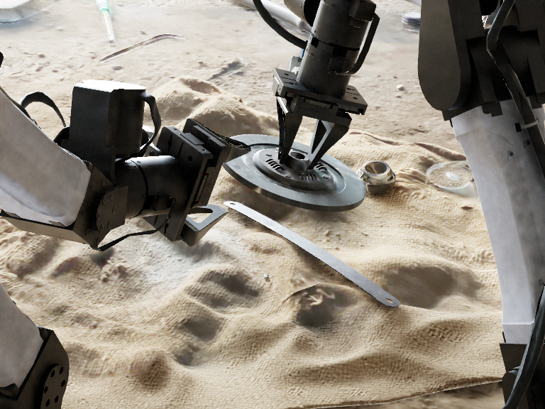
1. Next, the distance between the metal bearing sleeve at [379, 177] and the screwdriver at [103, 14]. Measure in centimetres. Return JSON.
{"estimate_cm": 84.7}
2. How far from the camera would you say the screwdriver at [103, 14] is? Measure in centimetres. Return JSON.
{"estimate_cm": 176.5}
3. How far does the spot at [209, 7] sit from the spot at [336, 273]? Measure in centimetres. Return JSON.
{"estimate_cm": 101.3}
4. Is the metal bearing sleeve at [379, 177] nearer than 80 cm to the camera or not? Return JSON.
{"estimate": false}
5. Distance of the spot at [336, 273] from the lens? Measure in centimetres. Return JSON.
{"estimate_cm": 101.4}
